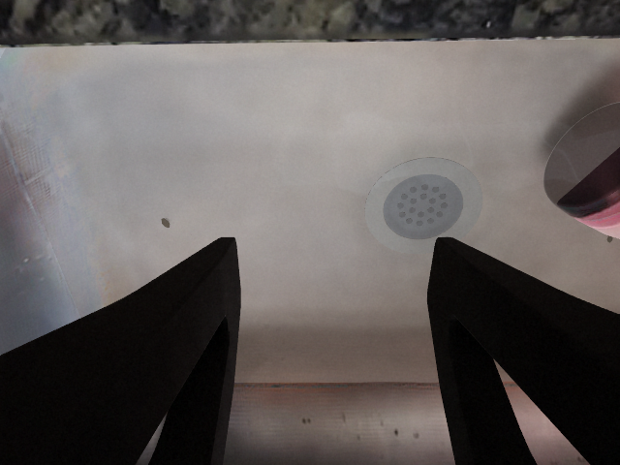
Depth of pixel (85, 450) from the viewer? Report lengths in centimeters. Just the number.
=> 3.5
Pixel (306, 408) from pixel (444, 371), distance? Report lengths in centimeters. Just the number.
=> 34.8
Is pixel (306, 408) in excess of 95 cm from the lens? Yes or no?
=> no
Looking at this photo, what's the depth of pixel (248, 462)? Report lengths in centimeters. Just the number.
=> 38.7
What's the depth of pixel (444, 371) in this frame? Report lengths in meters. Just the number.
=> 0.084
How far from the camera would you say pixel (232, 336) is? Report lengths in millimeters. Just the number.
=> 85
